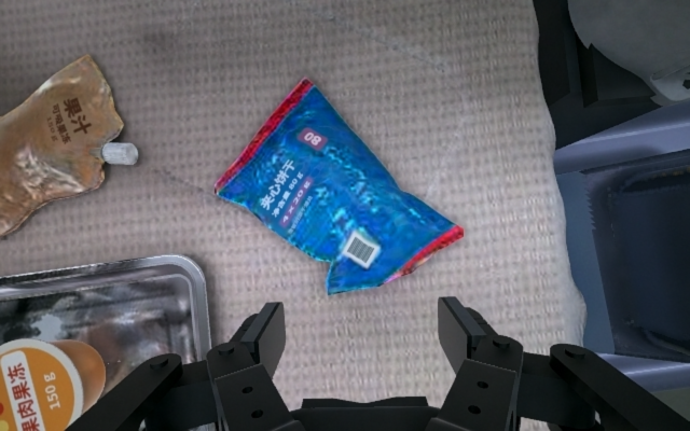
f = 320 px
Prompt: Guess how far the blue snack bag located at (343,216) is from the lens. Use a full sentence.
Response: The blue snack bag located at (343,216) appears at a camera distance of 26.2 cm.

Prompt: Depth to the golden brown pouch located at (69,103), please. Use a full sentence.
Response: The camera sees the golden brown pouch located at (69,103) at a depth of 28.9 cm.

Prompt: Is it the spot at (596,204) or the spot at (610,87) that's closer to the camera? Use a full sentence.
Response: In the depth comparison of the spot at (596,204) and the spot at (610,87), the closer one is the spot at (610,87).

